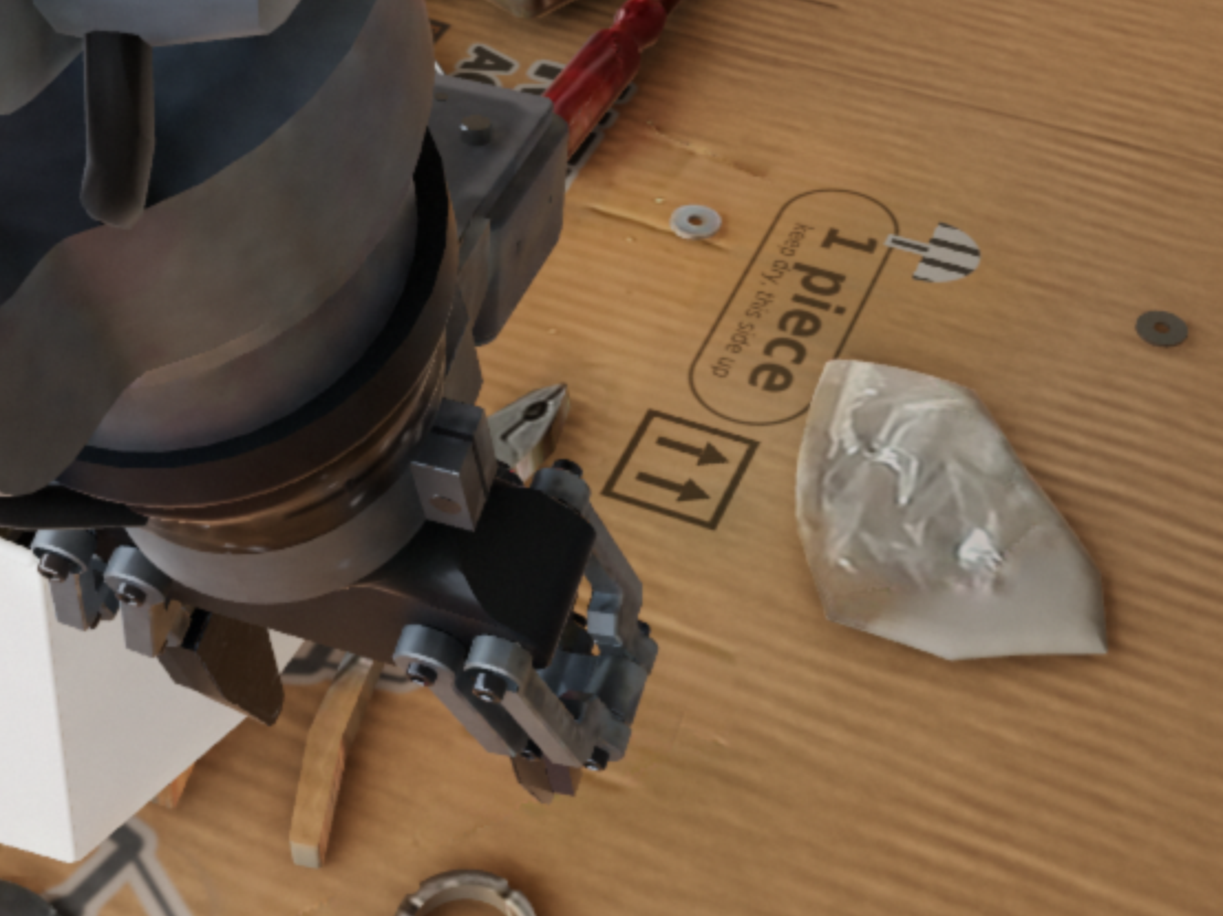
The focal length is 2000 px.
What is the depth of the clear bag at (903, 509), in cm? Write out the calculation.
Real size: about 8.3 cm
Opposite edges: (797, 509), (1057, 509)
Size in the image = 1057 - 797 = 260 px
Depth = focal length * real size / size in the image = 2000 * 8.3 / 260 = 63.8 cm
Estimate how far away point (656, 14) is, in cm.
80.7
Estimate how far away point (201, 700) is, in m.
0.529
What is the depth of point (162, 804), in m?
0.569
